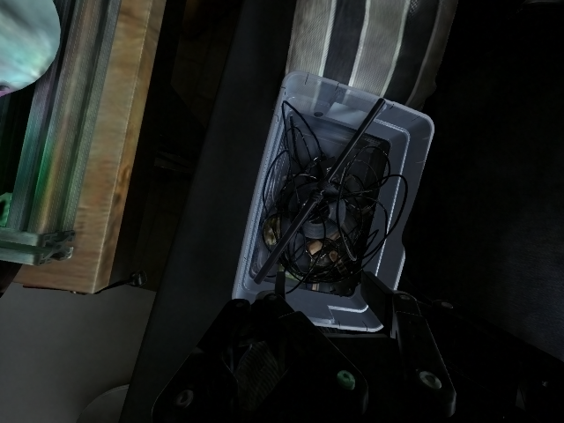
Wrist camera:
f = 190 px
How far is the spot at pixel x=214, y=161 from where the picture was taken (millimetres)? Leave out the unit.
536
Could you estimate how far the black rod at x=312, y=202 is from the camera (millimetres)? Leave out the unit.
466
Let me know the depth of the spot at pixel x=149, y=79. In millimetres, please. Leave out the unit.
276
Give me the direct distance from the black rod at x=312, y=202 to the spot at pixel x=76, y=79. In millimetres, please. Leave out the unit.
423
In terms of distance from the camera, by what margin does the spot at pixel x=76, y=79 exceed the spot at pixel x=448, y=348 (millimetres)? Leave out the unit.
116
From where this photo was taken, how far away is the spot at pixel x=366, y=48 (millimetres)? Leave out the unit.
430
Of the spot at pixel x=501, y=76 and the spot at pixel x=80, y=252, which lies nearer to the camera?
spot at pixel x=80, y=252
